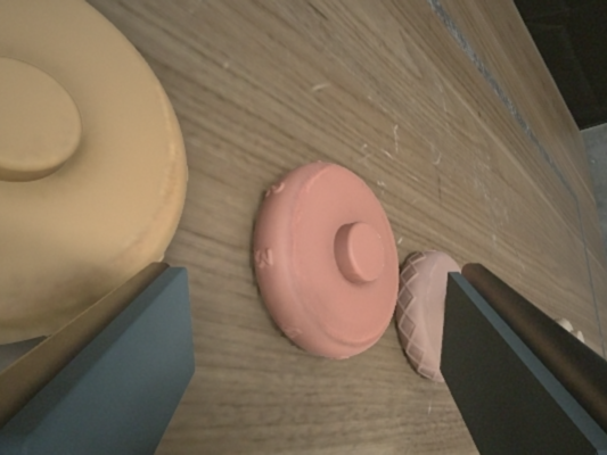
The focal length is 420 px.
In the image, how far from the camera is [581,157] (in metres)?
0.870

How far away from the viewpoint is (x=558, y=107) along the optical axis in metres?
0.775

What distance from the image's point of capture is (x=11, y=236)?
9.1 centimetres

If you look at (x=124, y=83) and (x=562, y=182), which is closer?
(x=124, y=83)

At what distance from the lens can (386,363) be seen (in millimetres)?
207

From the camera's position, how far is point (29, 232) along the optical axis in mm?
93

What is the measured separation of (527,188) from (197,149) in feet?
1.476

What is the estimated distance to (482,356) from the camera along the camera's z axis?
0.058 meters

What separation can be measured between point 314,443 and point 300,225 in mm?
85

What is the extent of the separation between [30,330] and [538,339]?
9.6 centimetres

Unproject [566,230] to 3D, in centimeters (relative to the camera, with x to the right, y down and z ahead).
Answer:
(39.2, 0.4, 60.0)

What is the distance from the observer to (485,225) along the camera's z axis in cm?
35.1

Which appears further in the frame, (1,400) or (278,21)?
(278,21)

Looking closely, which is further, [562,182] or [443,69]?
[562,182]

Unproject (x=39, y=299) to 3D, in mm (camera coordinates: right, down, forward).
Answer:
(-56, 15, 93)

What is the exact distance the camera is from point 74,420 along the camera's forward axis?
0.042 meters

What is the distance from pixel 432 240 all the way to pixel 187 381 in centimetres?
22.3
